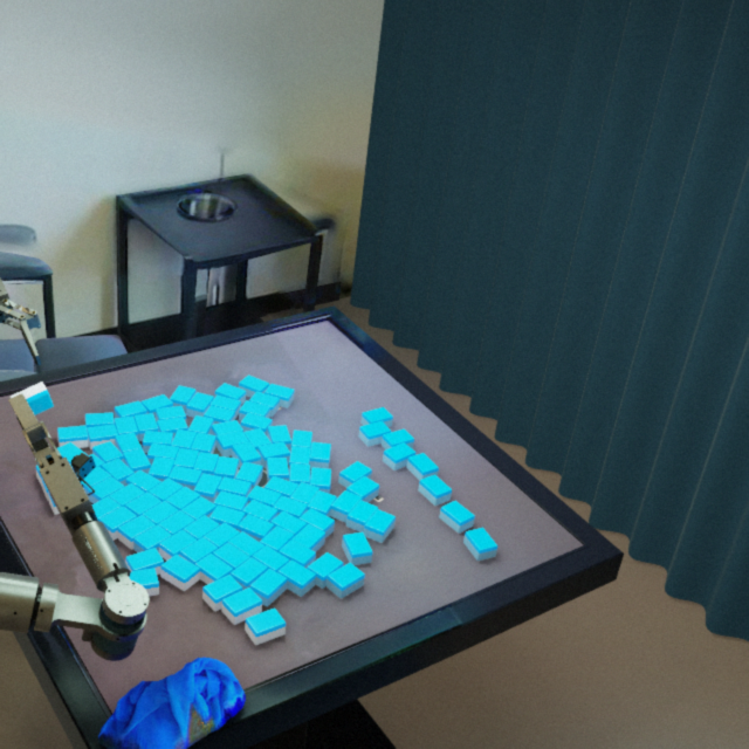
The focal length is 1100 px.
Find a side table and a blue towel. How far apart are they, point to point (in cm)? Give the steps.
Side table: pixel (211, 229), depth ≈ 322.8 cm
Blue towel: pixel (197, 700), depth ≈ 149.5 cm
Offset across the image ≈ 90.0 cm
Depth offset = 322.8 - 149.5 = 173.3 cm
Straight-line distance = sqrt(offset across the image^2 + depth offset^2) = sqrt(90.0^2 + 173.3^2) = 195.3 cm
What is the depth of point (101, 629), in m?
1.43
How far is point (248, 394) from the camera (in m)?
2.19
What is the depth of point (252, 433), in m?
2.05
